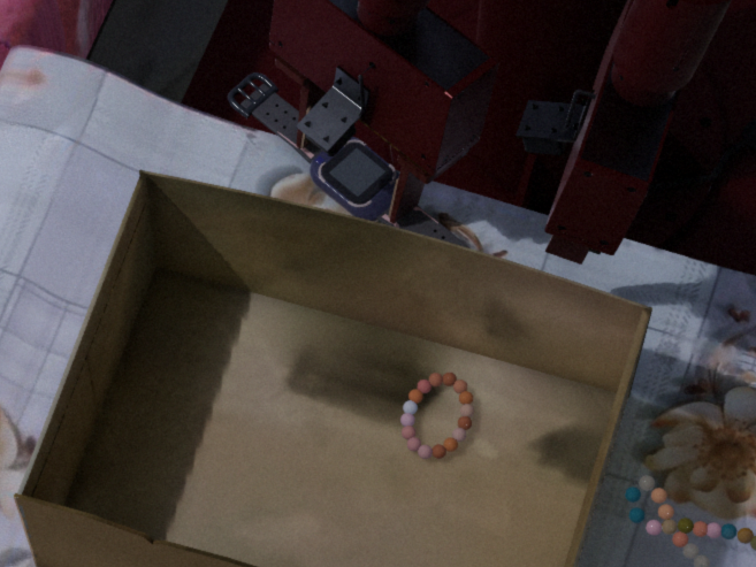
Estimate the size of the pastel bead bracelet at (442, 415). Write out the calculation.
Actual size: about 4.4 cm
Edges: (401, 415), (472, 415)
Size in pixels = 472 - 401 = 71 px
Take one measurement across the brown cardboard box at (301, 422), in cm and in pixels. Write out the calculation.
Actual size: about 33.4 cm
Edges: (72, 350), (592, 515)
Size in pixels = sqrt((592 - 72)^2 + (515 - 350)^2) = 546 px
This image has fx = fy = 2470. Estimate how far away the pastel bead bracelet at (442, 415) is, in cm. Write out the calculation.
Depth = focal length * actual size / size in pixels = 2470 * 4.4 / 71 = 153.1 cm
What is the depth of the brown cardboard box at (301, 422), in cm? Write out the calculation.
Depth = focal length * actual size / size in pixels = 2470 * 33.4 / 546 = 151.1 cm
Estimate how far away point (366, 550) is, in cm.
151.3
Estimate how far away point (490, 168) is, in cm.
186.7
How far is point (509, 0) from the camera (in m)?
1.662
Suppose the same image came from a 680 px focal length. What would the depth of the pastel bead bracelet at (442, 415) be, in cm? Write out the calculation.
Depth = focal length * actual size / size in pixels = 680 * 4.4 / 71 = 42.1 cm
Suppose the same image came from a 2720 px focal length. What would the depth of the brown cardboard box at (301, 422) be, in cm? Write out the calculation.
Depth = focal length * actual size / size in pixels = 2720 * 33.4 / 546 = 166.4 cm
